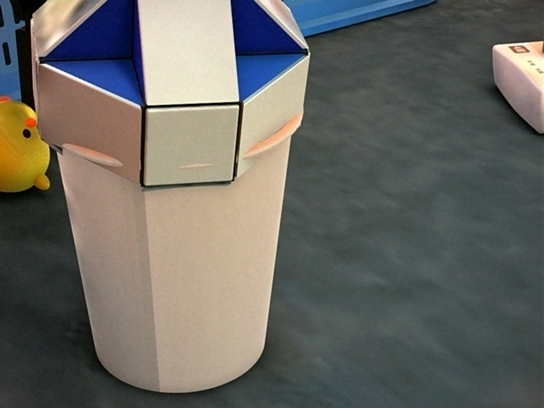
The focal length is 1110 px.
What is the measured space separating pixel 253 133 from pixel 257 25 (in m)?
0.03

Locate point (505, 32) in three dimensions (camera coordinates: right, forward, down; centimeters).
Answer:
(12.3, 58.4, -9.0)

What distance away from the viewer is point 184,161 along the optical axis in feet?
0.90

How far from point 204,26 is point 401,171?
7.54 inches

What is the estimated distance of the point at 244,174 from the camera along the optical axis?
0.29 m

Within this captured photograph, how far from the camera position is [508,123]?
48.6 cm

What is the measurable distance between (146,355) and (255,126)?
0.259ft

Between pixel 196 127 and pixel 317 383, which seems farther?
pixel 317 383

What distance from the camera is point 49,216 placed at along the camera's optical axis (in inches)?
16.16

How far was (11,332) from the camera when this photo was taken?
34.8 cm

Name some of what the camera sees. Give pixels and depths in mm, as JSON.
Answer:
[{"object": "white cup", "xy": [211, 279], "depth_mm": 302}]

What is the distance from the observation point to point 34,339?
34.5 centimetres

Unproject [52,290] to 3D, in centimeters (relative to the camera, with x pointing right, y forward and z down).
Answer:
(-7.3, 36.8, 2.9)

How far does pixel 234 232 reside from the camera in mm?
297

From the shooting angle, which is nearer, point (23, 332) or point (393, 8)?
point (23, 332)

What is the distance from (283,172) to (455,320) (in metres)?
0.09

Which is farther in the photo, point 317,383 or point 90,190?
point 317,383

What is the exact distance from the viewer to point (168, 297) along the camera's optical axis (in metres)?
0.30
